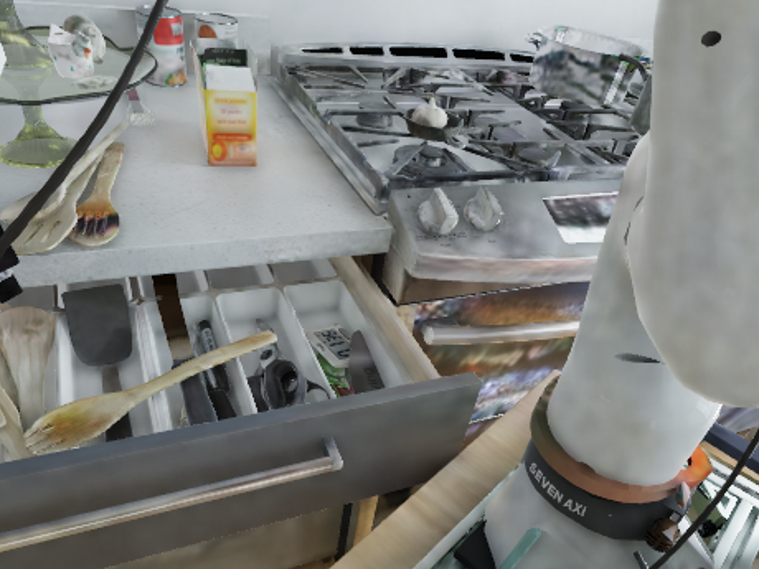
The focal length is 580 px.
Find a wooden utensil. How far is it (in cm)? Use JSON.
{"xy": [78, 414], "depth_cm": 59.8}
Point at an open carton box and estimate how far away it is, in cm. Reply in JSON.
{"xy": [221, 117], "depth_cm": 79.3}
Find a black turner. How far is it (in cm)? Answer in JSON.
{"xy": [108, 320], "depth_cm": 72.6}
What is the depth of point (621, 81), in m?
1.151
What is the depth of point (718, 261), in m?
0.262
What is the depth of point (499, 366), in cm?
100.3
